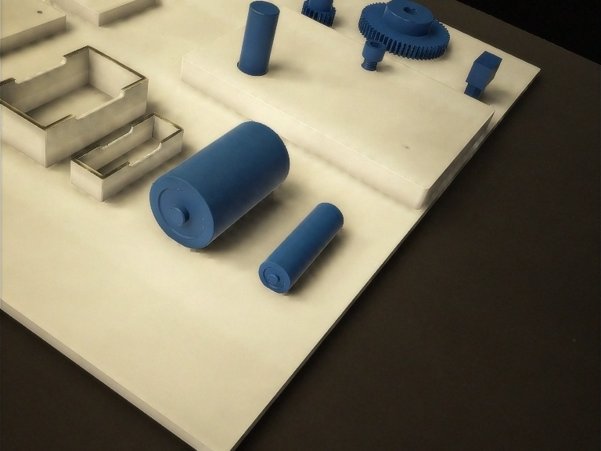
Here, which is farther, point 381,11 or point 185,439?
point 381,11

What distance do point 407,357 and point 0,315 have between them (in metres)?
0.15

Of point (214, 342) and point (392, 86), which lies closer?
point (214, 342)

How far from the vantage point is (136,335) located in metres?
0.25

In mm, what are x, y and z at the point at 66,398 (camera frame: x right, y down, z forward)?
(-79, 58, 235)

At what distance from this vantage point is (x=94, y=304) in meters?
0.26

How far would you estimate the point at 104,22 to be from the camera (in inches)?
16.02

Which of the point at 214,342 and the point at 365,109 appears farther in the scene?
the point at 365,109

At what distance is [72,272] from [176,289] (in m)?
0.04

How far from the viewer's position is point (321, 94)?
378 mm

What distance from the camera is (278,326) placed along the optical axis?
270mm

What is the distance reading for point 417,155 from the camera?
35.5cm

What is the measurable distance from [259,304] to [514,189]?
183 mm

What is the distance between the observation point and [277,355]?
26.0cm

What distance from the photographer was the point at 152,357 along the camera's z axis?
0.25 meters

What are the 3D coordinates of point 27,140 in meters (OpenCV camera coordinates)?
(-0.118, -0.037, 0.303)

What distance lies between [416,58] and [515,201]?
135mm
